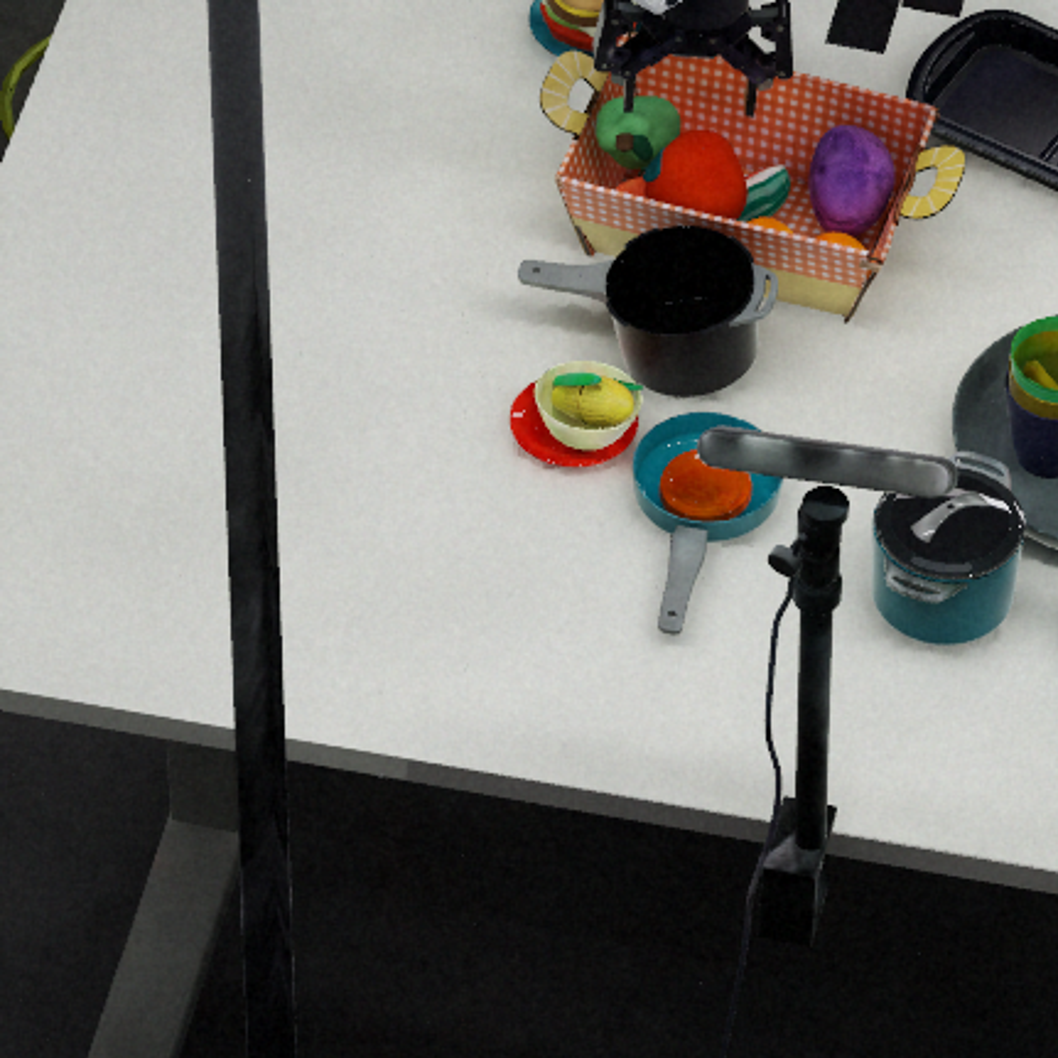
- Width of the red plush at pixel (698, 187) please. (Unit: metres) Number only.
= 0.07
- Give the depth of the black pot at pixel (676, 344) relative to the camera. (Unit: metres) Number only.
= 4.46
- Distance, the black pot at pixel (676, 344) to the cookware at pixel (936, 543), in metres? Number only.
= 0.29
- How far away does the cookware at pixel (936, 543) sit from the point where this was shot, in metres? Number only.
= 4.32
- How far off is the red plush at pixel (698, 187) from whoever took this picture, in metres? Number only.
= 4.52
